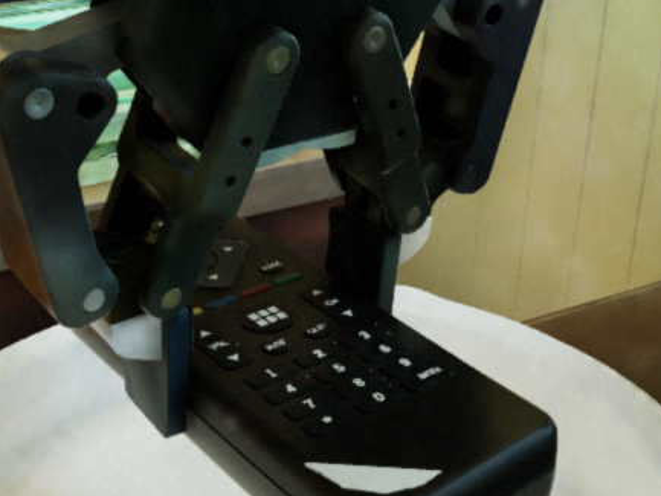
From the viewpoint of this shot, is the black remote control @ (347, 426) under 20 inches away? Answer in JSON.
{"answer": true}
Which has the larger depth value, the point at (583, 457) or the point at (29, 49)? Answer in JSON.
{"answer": "point at (583, 457)"}
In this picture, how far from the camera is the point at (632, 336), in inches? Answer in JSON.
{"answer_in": 17.4}
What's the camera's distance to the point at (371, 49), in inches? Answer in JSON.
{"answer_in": 9.6}
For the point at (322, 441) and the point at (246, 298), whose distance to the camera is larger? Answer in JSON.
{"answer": "point at (246, 298)"}
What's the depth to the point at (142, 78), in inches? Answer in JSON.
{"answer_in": 8.8}
